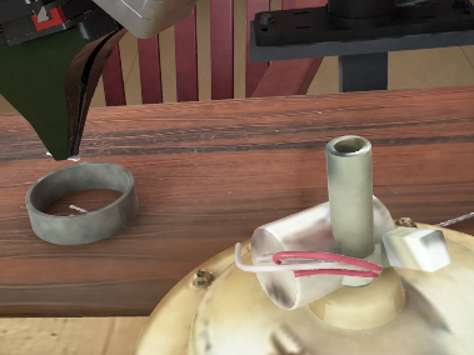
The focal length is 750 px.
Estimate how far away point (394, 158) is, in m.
0.509
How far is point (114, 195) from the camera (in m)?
0.507
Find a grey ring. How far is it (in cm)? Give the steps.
Position in the image: (80, 180)
Opposite edges: (30, 216), (135, 190)
Apparent span = √((135 − 30)² + (216 − 190)²) = 108 px
Physical span ≈ 6.7 cm
Depth = focal length × physical span / apparent span = 750 × 6.7 / 108 = 46.5 cm
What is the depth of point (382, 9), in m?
0.661
